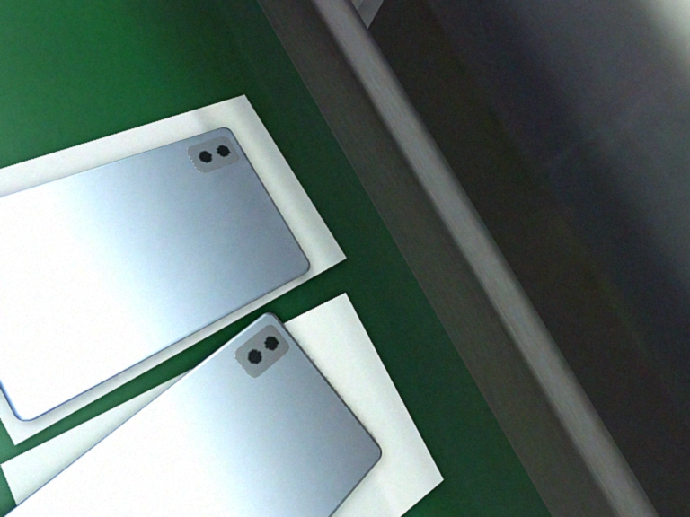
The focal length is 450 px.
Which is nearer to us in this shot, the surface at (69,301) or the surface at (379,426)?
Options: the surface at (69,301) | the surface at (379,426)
the surface at (69,301)
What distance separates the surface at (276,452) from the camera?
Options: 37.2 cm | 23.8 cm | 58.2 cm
37.2 cm
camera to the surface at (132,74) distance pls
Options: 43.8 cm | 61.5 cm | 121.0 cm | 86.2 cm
43.8 cm
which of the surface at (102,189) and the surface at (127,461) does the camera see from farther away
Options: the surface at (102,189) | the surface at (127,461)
the surface at (102,189)
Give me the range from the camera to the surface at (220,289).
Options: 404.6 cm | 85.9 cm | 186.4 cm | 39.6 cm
39.6 cm
